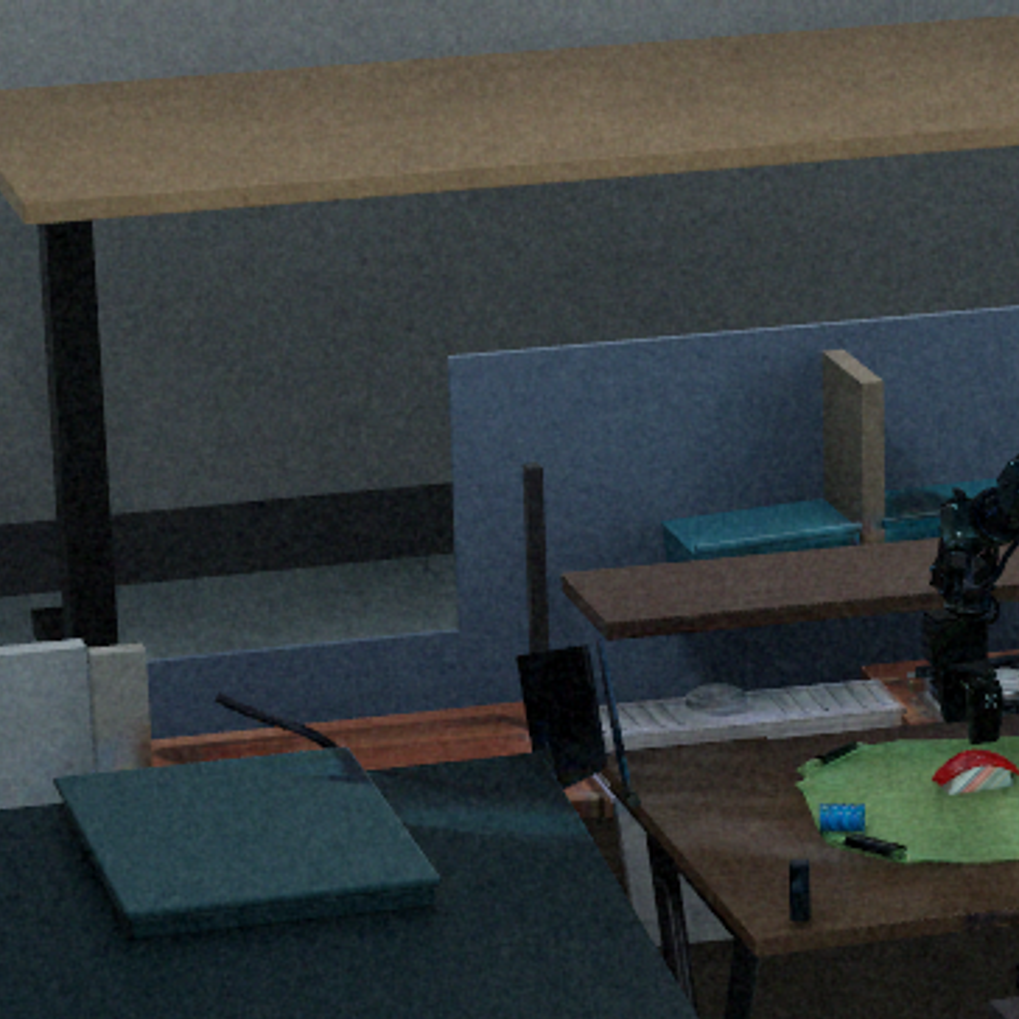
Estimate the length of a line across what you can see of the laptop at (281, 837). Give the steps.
True size ≈ 24.3 cm
Endpoints: (91, 859), (402, 824)
Apparent size = sqrt((402 - 91)^2 + (859 - 824)^2) = 313 px
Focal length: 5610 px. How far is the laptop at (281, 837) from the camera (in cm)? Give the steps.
Depth = focal length * true size / apparent size = 5610 * 24.3 / 313 = 435.5 cm
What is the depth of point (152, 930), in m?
4.17
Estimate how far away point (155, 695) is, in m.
5.12
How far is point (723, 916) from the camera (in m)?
4.27
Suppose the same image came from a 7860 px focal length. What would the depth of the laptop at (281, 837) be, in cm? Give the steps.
Depth = focal length * true size / apparent size = 7860 * 24.3 / 313 = 610.2 cm
